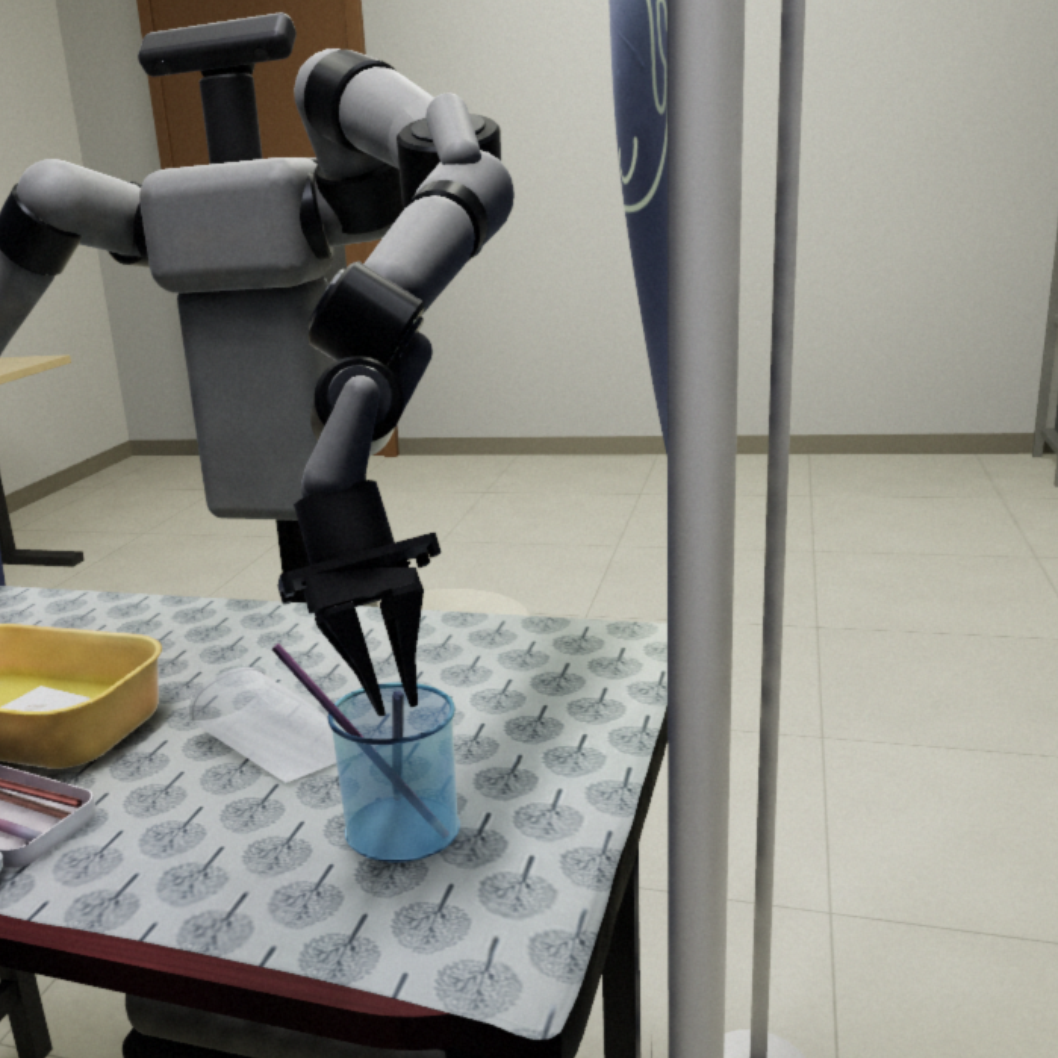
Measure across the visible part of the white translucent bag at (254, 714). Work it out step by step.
Real size: about 12.7 cm
Opposite edges: (205, 682), (331, 764)
Apparent size = sqrt((331 - 205)^2 + (764 - 682)^2) = 150 px
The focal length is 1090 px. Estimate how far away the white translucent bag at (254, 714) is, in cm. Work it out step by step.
Depth = focal length * real size / apparent size = 1090 * 12.7 / 150 = 92.3 cm
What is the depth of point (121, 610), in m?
1.287
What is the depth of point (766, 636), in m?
1.268
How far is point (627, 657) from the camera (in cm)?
104.2
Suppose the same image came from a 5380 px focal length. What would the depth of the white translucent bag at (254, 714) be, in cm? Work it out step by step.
Depth = focal length * real size / apparent size = 5380 * 12.7 / 150 = 455.5 cm
